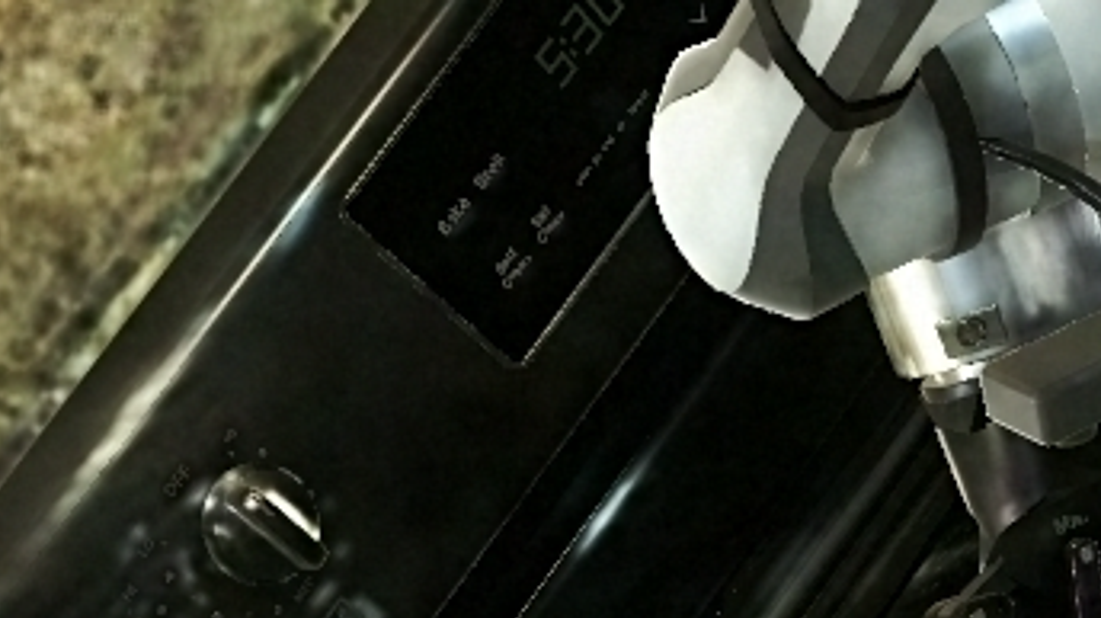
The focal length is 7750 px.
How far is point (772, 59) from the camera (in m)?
2.549
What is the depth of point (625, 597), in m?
3.080
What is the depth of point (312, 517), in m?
2.935
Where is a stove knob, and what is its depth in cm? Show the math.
Pixel: (273, 533)
Edge pixels: (240, 464), (279, 582)
Span in the image = sqrt((279 - 240)**2 + (582 - 464)**2) = 124 px
Actual span ~ 4.7 cm
Distance from the camera = focal length * actual span / span in the image = 7750 * 4.7 / 124 = 293.8 cm
